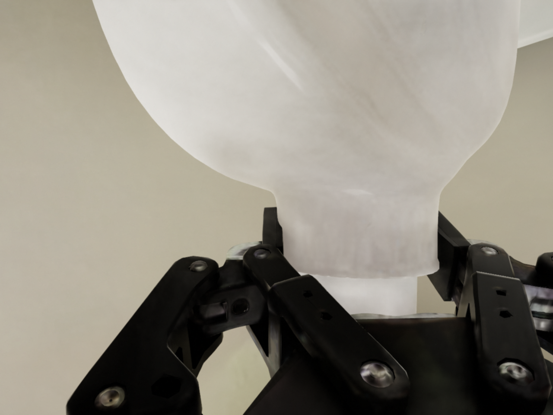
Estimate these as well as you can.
(1) Estimate how far from the lens point column 66, row 43 is.
Solution: 70.8cm
(2) Report the point-to-point distance between point column 66, row 43 and point column 6, row 21.
Solution: 8.8cm
(3) From this vantage point, how far off is point column 328, row 76?
Solution: 9.1cm
(4) quick q: point column 147, row 388 under 11cm from the cam?
Solution: Yes
